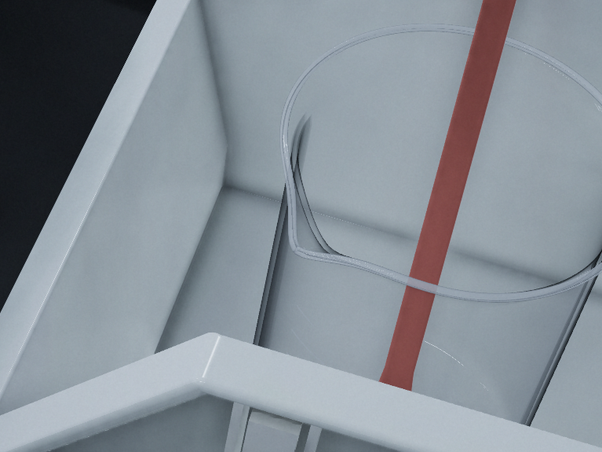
camera-to-pixel (36,186) distance: 411 mm
farther from viewpoint the red stirring stick at (456,159) vs pixel (30,235): Pixel (30,235)
the red stirring stick at (456,159) distance from pixel (30,235): 125 mm
direct distance pixel (36,186)–pixel (363,24): 100 mm
pixel (164,45) camera depth: 359 mm
measured depth of pixel (133,395): 256 mm
pixel (191,237) observed depth: 388 mm
